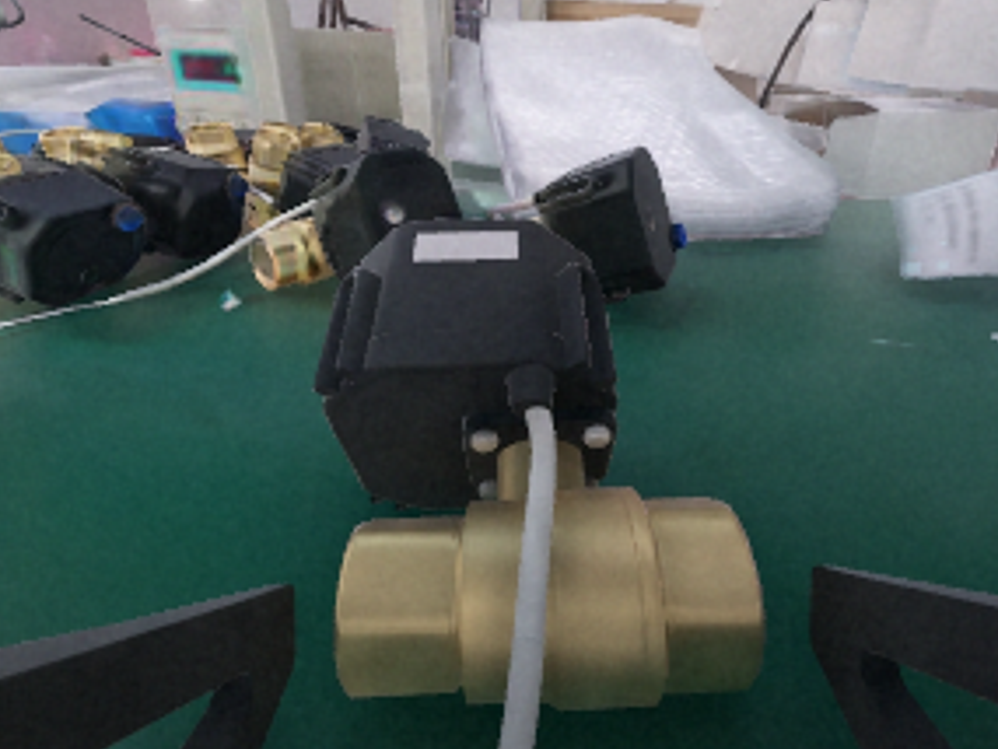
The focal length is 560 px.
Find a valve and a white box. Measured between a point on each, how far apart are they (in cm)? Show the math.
Valve: at (204, 211), depth ≈ 32.8 cm
White box: at (905, 29), depth ≈ 47.2 cm
Gap in the image plane ≈ 53.5 cm
Depth gap = 47.2 − 32.8 = 14.4 cm
Distance = √(gap in the image plane² + depth gap²) = √(53.5² + 14.4²) = 55.4 cm
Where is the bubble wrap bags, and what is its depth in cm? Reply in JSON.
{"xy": [565, 117], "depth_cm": 41.9}
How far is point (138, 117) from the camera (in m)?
0.58
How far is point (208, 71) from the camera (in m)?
0.57
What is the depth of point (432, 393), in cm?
10.3
